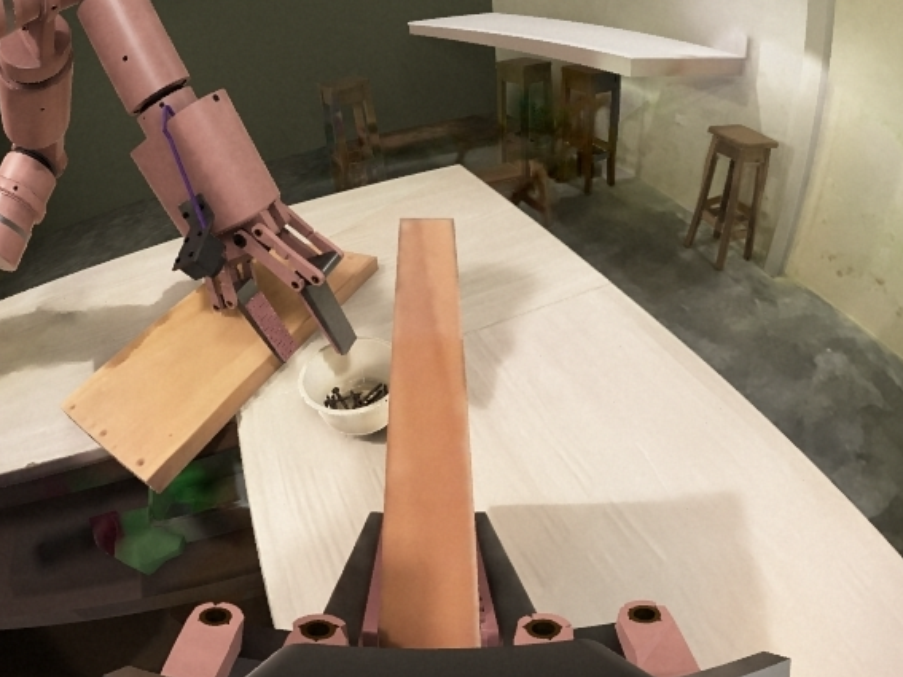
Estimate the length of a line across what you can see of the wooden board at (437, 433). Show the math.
Real span ≈ 1.9 cm
Opposite edges: (387, 433), (469, 433)
Span in the image = 469 - 387 = 82 px
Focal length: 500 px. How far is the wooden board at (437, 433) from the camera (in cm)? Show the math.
Depth = focal length × real span / span in the image = 500 × 1.9 / 82 = 11.6 cm
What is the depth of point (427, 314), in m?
0.138
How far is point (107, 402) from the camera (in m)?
0.427
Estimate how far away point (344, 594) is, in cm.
8.8
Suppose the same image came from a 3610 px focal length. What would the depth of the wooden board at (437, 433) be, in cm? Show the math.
Depth = focal length × real span / span in the image = 3610 × 1.9 / 82 = 83.6 cm
